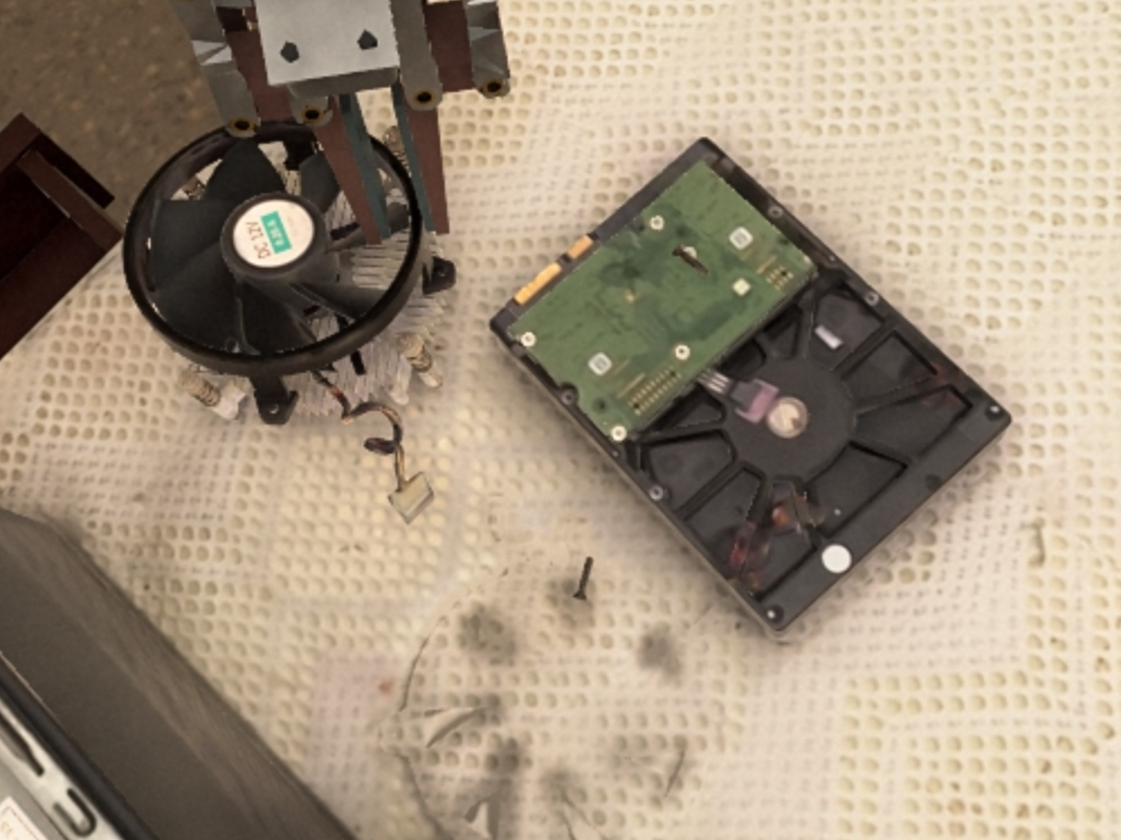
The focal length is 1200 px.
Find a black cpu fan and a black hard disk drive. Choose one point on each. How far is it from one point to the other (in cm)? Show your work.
Black cpu fan: at (205, 297), depth ≈ 38.6 cm
Black hard disk drive: at (702, 398), depth ≈ 39.5 cm
Gap in the image plane ≈ 16.3 cm
Depth gap = 39.5 − 38.6 = 0.9 cm
Total distance = √(gap in the image plane² + depth gap²) = √(16.3² + 0.9²) = 16.3 cm
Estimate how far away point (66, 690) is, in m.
0.32
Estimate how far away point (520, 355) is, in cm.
40.4
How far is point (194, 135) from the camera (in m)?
1.40
